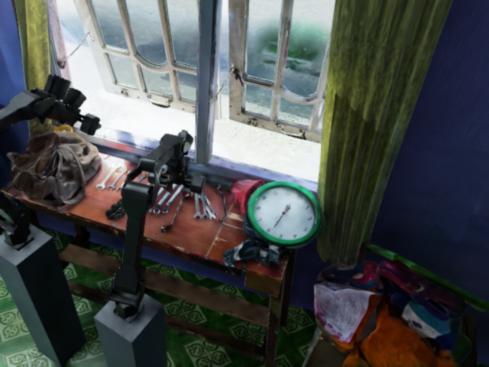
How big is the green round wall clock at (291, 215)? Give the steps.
Real size ~ 27.4 cm
Endpoints: (246, 204), (321, 223)
Size in pixels = sqrt((321 - 246)**2 + (223 - 204)**2) = 77 px
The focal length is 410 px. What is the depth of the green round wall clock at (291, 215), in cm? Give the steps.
Depth = focal length * real size / size in pixels = 410 * 27.4 / 77 = 145.9 cm
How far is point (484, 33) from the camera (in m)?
1.104
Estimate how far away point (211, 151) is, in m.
1.605
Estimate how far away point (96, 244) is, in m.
2.268
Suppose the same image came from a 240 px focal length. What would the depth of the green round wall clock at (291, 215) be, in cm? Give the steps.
Depth = focal length * real size / size in pixels = 240 * 27.4 / 77 = 85.4 cm
